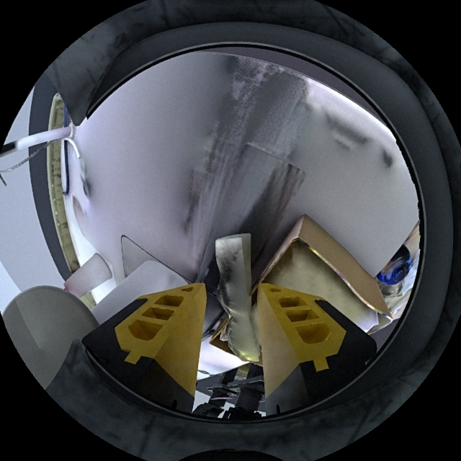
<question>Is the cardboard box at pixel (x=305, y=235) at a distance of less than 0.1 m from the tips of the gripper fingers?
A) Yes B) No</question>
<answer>A</answer>
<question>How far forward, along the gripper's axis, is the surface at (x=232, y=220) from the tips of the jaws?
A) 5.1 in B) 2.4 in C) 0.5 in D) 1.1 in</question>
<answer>B</answer>
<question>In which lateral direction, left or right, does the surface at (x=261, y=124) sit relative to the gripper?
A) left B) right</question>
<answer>B</answer>
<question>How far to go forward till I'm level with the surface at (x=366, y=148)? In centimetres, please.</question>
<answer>2.9 cm</answer>
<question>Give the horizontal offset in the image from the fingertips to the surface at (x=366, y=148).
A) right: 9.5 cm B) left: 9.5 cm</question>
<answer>A</answer>
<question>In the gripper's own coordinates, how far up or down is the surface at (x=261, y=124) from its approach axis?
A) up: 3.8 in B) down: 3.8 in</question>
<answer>A</answer>
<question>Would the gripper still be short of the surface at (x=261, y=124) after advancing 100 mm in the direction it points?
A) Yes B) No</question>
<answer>B</answer>
